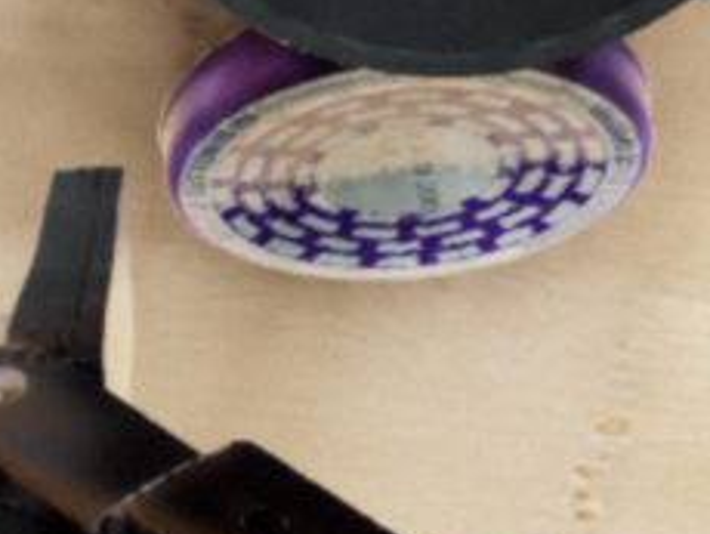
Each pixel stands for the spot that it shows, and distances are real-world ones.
**Question:** Tell me how far it is between pixel column 674, row 81 and pixel column 189, row 362.
**Answer:** About 88 millimetres.

**Question:** Looking at this photo, what's the depth of pixel column 285, row 285?
**Answer:** Close to 242 millimetres.

**Question:** Let me know the depth of pixel column 674, row 81.
**Answer:** 234 millimetres or so.

